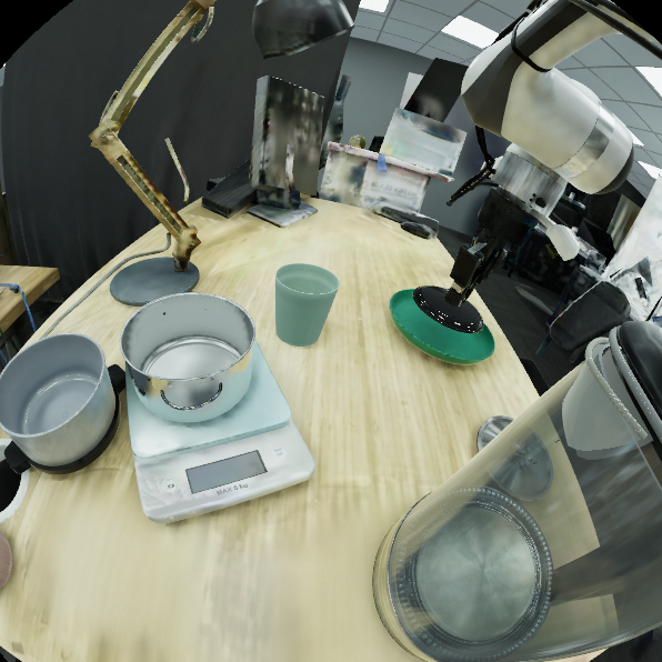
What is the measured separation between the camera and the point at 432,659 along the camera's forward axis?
10.6 centimetres

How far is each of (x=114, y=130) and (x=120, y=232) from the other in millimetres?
1182

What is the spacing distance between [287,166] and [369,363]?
620 millimetres

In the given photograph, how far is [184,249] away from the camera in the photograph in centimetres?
42.5

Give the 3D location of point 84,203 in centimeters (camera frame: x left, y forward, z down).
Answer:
(116.7, 107.2, -63.7)

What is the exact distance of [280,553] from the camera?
0.609ft

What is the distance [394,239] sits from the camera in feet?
2.697

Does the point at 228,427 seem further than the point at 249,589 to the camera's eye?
Yes

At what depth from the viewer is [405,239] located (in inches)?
33.46

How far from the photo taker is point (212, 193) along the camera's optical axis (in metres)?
0.759

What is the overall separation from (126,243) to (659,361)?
63.96 inches

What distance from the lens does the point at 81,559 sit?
0.132m

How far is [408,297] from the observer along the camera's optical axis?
1.728 ft

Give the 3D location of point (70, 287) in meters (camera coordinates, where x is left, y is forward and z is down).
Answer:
(1.479, 1.323, -0.291)

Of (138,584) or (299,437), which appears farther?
(299,437)

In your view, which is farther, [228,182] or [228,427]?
[228,182]

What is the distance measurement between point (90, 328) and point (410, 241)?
0.789 meters
